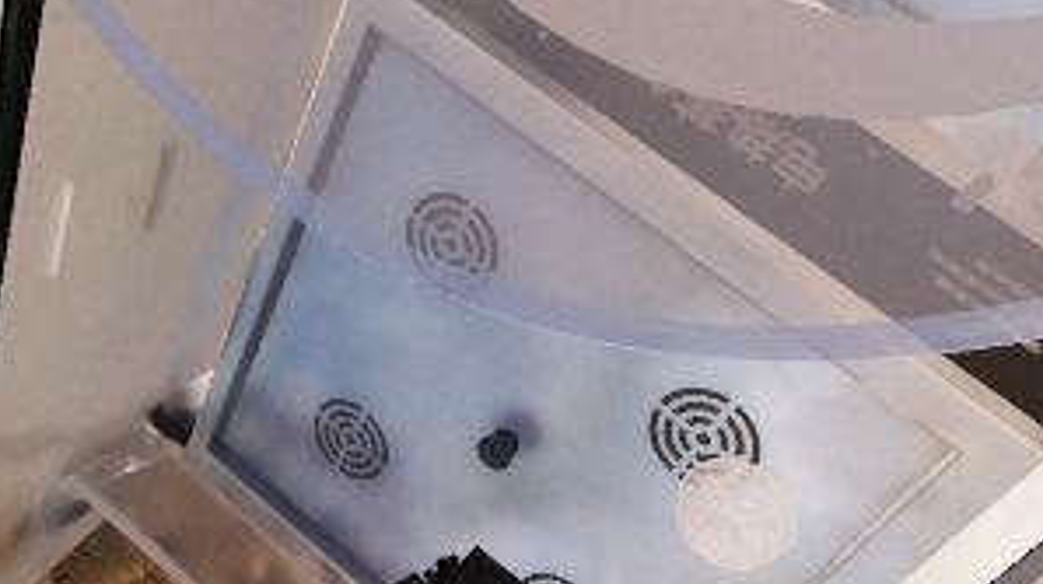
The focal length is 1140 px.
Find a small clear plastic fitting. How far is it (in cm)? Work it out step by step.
Position in the image: (747, 536)
Endpoints: (690, 469), (776, 555)
Span in pixels = sqrt((776 - 690)**2 + (555 - 469)**2) = 122 px
Actual span ~ 7.3 cm
Depth = focal length * actual span / span in pixels = 1140 * 7.3 / 122 = 68.2 cm
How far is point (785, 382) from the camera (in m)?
0.67
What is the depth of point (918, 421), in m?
0.62
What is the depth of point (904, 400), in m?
0.62
